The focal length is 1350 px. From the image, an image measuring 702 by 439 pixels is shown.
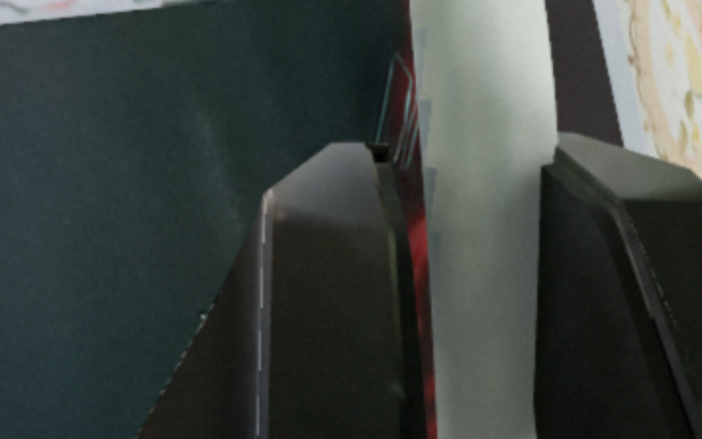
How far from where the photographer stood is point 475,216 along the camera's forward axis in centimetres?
9.7

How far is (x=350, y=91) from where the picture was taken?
1.153ft

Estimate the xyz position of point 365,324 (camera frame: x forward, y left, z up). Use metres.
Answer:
(0.070, -0.001, -0.005)

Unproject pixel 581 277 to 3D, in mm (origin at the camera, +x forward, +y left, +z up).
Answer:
(83, -14, -4)

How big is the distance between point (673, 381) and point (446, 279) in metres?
0.034

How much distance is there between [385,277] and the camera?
2.90 inches

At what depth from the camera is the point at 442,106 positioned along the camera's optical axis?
9.7 centimetres

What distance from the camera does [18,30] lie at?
9.73 inches

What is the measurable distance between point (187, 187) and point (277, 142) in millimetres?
39

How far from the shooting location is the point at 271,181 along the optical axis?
31.2cm

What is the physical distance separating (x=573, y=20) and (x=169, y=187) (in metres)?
0.268

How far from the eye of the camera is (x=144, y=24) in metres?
0.280

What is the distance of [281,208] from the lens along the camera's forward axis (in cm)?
8.2

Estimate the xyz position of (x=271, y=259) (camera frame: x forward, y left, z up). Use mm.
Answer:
(75, 4, -2)

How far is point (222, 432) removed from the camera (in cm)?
7.3
